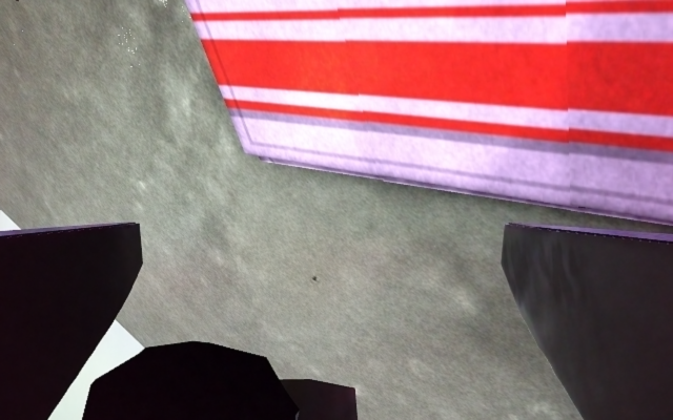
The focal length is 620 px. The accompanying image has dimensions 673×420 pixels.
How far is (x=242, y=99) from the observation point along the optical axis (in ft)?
0.83

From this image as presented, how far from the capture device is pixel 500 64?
0.18 m

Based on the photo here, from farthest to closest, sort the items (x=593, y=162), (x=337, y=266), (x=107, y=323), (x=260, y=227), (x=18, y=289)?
(x=260, y=227), (x=337, y=266), (x=593, y=162), (x=107, y=323), (x=18, y=289)

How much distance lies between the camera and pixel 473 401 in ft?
1.01

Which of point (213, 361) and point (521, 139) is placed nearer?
point (213, 361)

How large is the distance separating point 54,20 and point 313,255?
0.19 meters

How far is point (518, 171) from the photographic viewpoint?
196 millimetres

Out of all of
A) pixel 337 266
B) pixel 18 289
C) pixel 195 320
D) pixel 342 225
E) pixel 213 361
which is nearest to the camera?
pixel 213 361

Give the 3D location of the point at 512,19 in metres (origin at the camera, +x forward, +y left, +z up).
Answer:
(0.166, -0.047, 0.051)

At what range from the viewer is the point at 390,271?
28.5 centimetres

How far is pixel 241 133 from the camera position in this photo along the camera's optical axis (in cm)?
26.7

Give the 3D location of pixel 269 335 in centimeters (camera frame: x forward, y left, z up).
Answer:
(39.4, 4.3, -8.0)

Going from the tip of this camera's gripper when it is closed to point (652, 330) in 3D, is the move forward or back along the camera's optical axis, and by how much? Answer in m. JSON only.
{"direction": "back", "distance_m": 0.056}

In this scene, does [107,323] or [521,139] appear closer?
[107,323]

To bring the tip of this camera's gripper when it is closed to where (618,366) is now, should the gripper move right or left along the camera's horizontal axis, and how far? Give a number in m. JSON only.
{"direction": "right", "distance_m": 0.045}

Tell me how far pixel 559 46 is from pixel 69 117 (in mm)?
311

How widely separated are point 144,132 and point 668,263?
30.4 cm

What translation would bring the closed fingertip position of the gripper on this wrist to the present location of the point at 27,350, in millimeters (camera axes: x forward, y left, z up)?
(-43, 44, -16)

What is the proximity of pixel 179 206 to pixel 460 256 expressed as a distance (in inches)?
7.21

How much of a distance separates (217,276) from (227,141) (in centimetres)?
11.9

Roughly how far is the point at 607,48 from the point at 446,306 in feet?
0.48

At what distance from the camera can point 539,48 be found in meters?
0.17

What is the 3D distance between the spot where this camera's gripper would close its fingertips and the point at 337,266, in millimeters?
171

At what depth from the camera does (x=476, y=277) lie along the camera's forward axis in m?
0.26

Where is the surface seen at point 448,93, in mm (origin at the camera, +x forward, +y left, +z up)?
(192, -35, 36)

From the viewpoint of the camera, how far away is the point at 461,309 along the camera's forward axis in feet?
0.89
